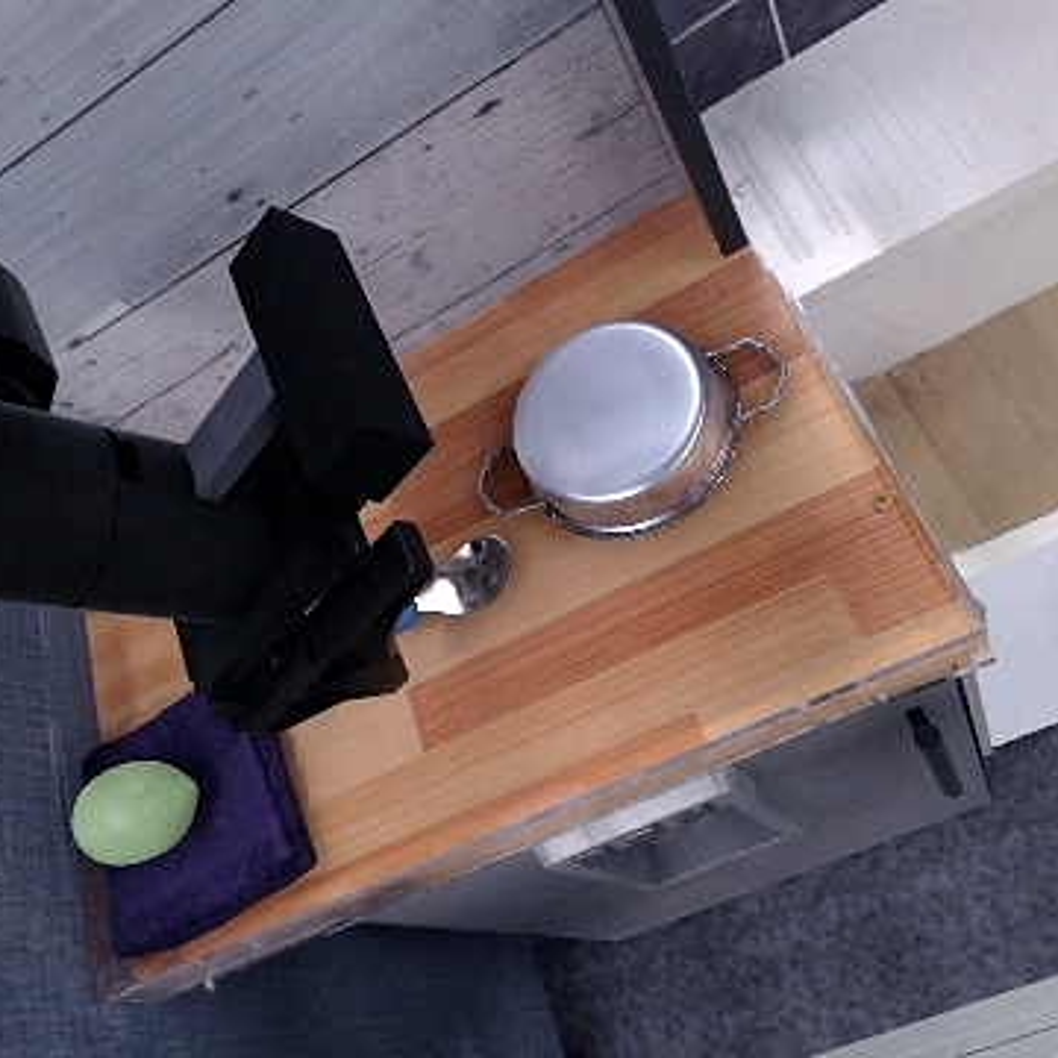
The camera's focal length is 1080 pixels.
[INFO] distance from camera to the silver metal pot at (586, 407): 461 mm
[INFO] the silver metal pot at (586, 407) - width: 95 mm
